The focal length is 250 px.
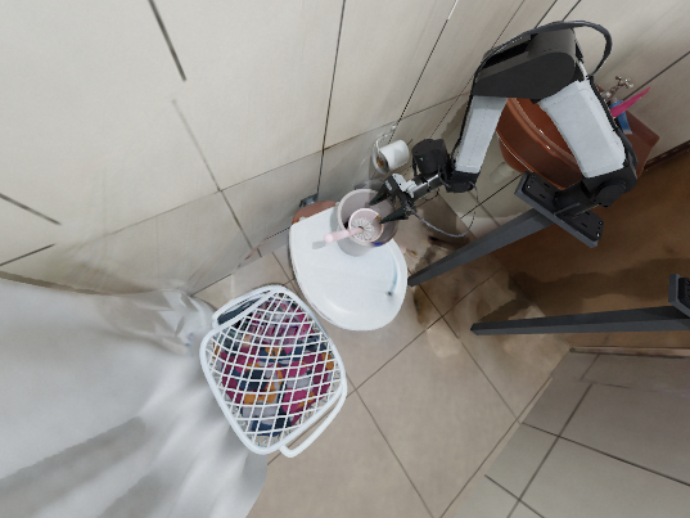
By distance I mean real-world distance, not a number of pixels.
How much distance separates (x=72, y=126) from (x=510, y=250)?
5.431ft

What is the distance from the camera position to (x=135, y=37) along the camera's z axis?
0.953 feet

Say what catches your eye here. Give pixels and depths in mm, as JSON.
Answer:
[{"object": "white toilet paper roll", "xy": [392, 151], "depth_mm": 846}, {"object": "pink handled brush", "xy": [359, 230], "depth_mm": 721}, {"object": "white lattice", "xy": [224, 402], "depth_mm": 731}, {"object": "white toilet lid", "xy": [347, 302], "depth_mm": 796}]

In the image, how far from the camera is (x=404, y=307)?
1269 mm

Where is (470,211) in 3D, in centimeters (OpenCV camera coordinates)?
(74.1, -29.2, 141.5)

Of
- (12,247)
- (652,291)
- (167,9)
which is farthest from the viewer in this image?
(652,291)

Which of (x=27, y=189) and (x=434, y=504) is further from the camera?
(x=434, y=504)

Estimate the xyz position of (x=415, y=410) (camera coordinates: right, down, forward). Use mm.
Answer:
(317, 658, 1142)

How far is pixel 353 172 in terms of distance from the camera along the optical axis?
979 mm

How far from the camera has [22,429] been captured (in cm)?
37.1

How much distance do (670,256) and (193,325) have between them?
1763 millimetres

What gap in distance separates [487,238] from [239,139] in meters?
0.73

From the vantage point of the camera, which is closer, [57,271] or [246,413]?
[57,271]

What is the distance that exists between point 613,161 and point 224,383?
40.92 inches

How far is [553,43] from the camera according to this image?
1.034ft

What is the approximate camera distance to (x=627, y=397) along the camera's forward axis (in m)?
0.99

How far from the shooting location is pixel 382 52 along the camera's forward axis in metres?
0.52

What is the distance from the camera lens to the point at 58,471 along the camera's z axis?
1.422ft
